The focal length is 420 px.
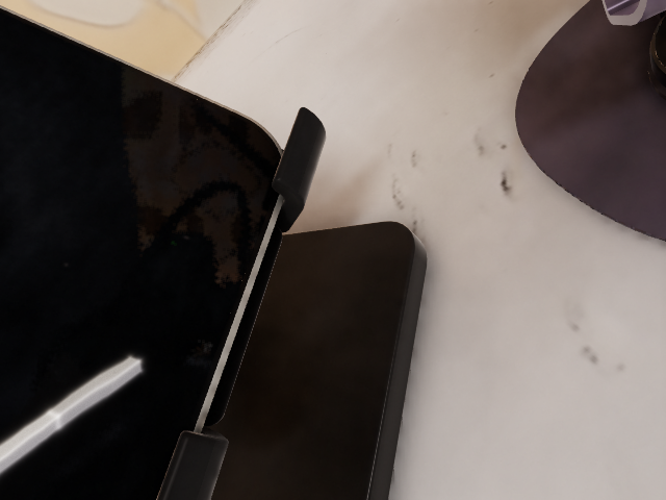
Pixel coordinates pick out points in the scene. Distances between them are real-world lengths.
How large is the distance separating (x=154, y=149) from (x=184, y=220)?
0.042 feet

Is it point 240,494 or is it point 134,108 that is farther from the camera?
point 240,494

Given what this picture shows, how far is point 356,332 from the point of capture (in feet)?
0.309

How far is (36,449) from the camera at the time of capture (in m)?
0.051

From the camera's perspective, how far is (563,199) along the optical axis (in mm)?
90

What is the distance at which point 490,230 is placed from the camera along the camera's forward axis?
9.7 cm

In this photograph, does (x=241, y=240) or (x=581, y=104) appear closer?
(x=241, y=240)

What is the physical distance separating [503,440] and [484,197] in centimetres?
5.4

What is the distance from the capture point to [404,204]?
116 mm

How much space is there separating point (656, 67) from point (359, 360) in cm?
8.3

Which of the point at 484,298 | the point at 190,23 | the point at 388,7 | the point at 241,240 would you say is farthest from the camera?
the point at 190,23

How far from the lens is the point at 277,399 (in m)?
0.099

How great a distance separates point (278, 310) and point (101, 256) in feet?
0.189

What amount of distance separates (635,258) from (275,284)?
83mm

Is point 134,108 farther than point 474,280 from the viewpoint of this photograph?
No

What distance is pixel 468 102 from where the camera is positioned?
0.393 feet

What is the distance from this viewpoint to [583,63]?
101mm

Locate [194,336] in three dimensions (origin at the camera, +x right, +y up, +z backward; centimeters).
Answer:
(-2.0, -1.3, -6.1)

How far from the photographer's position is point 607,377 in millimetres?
71

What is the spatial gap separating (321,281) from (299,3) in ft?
0.617

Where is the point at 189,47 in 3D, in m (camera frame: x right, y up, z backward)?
(-0.112, 0.158, -0.330)

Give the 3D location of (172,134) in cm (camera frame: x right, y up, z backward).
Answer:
(-2.6, 1.9, -7.0)

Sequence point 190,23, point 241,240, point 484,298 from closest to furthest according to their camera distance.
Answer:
point 241,240, point 484,298, point 190,23
